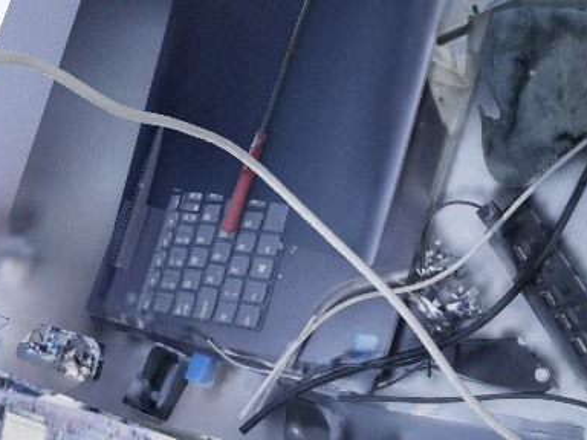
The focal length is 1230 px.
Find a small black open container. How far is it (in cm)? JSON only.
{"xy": [152, 397], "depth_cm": 94.6}
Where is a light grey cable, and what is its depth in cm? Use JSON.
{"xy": [32, 60], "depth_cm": 54.0}
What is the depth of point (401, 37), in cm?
94.4
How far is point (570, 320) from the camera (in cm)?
82.5
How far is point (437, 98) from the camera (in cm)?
92.8
